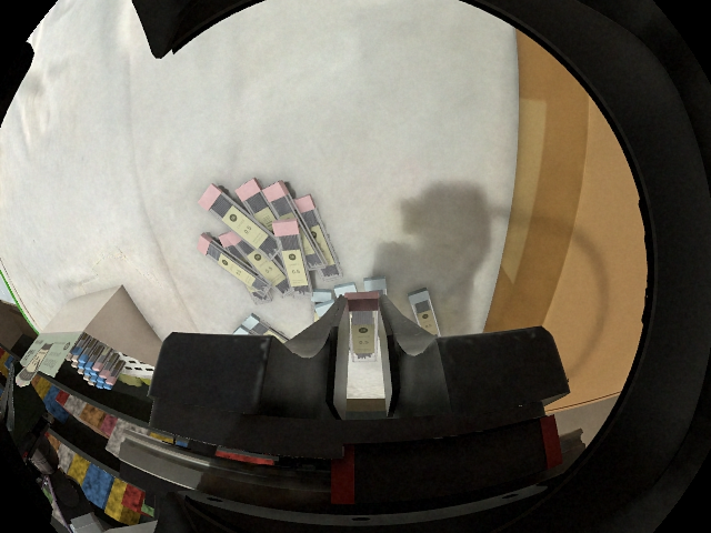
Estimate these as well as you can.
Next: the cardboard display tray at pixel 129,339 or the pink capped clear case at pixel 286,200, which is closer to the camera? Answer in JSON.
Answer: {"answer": "pink capped clear case"}
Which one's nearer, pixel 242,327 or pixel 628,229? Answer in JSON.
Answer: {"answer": "pixel 628,229"}
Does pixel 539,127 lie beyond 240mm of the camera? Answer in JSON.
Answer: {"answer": false}
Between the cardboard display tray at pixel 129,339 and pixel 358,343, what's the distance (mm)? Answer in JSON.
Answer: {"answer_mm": 268}
